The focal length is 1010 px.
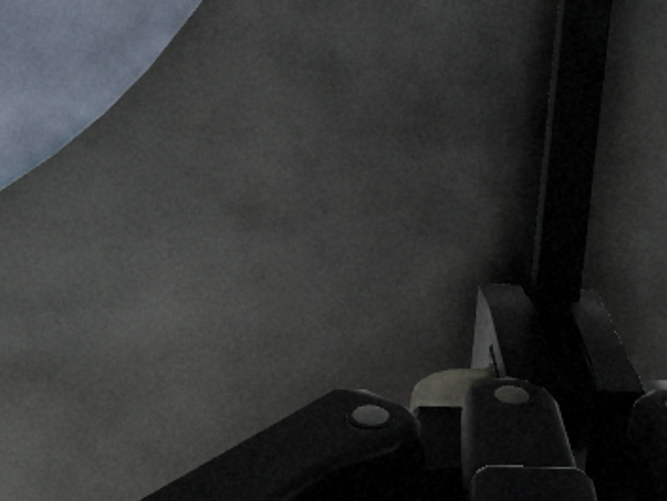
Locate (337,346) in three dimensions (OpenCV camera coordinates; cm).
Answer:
(0.1, 1.6, 16.9)

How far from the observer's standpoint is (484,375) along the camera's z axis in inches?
5.52

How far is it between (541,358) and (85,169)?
0.232ft

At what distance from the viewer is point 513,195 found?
165 millimetres

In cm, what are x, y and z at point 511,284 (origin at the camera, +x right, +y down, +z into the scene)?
(3.0, 0.6, 17.1)

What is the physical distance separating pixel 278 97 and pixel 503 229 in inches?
1.72

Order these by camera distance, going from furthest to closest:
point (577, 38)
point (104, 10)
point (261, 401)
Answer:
point (261, 401)
point (577, 38)
point (104, 10)

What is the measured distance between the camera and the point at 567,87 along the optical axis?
151 mm

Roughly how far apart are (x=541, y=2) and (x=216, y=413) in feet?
0.28

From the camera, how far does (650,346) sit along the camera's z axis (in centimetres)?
18.1

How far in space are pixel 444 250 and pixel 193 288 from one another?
1.61 inches

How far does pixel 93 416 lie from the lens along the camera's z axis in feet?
0.54

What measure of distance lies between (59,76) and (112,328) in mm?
64

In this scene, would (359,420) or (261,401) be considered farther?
(261,401)

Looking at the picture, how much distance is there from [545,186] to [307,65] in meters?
0.04

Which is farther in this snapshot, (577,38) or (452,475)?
(577,38)

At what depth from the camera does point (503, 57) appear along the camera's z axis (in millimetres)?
155

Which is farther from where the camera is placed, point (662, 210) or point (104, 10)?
point (662, 210)

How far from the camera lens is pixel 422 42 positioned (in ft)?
0.50

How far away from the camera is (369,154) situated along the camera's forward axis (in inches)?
6.19

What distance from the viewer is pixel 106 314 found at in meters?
0.16

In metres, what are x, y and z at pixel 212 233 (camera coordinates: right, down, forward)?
(-0.019, -0.003, 0.157)

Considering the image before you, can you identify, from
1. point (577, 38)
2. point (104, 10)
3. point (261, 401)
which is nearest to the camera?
point (104, 10)
